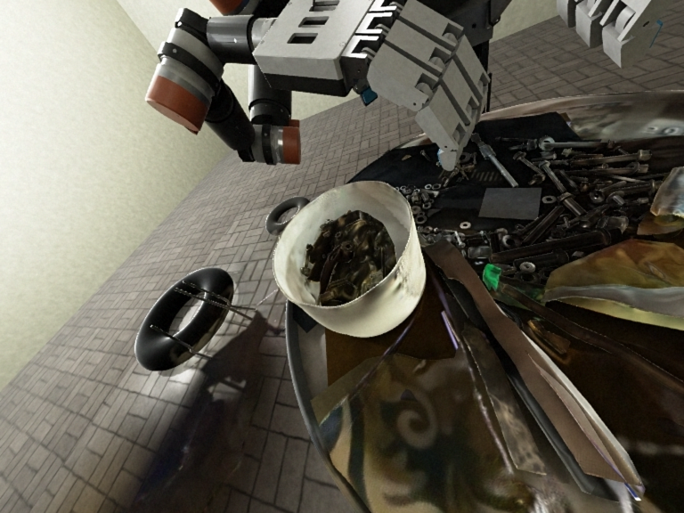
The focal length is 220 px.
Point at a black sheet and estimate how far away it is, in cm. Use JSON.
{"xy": [469, 191], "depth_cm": 32.6}
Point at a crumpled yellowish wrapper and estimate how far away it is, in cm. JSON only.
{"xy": [650, 298], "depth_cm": 15.3}
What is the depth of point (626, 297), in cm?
15.8
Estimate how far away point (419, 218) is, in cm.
33.2
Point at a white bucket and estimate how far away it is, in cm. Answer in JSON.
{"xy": [388, 305], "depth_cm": 18.8}
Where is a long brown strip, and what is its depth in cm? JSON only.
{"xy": [565, 422], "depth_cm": 13.3}
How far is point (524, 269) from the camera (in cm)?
21.1
